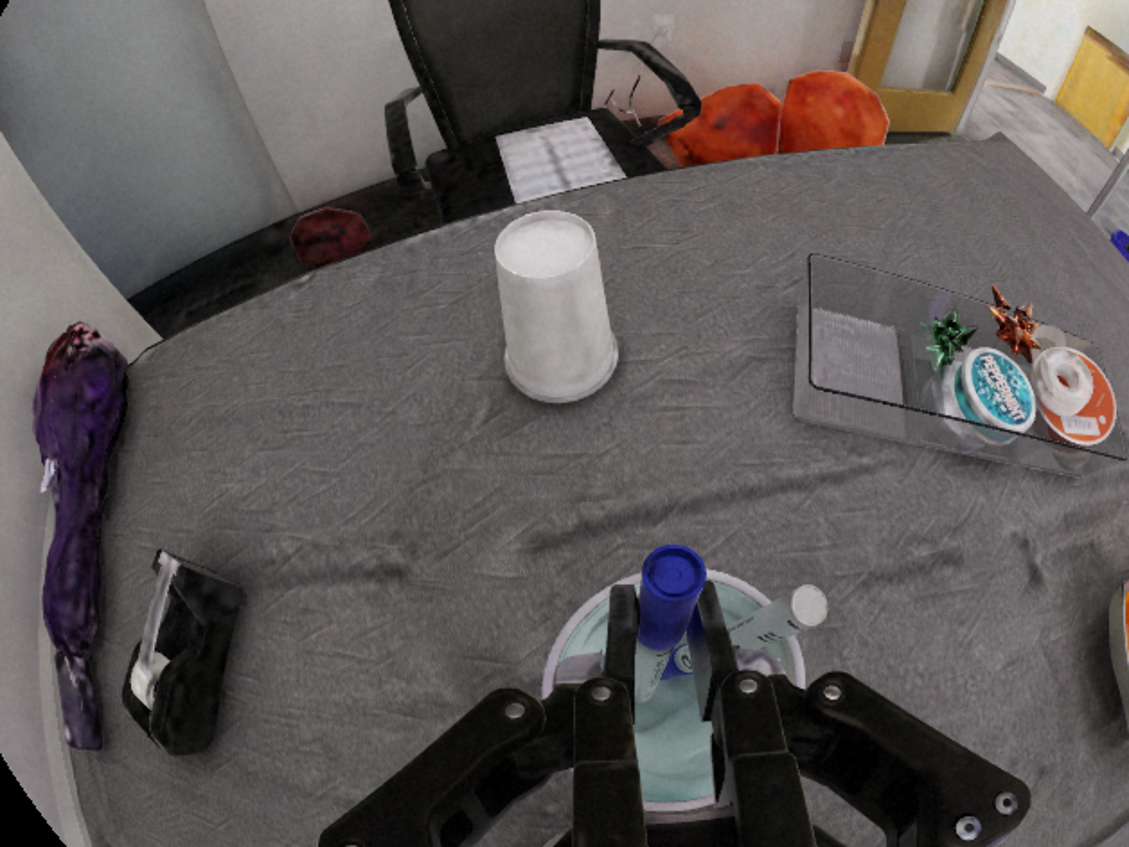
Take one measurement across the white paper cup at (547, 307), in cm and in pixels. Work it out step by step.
Real size ≈ 6.7 cm
Edge pixels: (503, 315), (605, 298)
Size in the image = √((605 − 503)² + (315 − 298)²) = 103 px
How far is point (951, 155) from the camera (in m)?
0.58
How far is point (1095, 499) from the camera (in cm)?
30.6
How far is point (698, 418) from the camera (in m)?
0.36
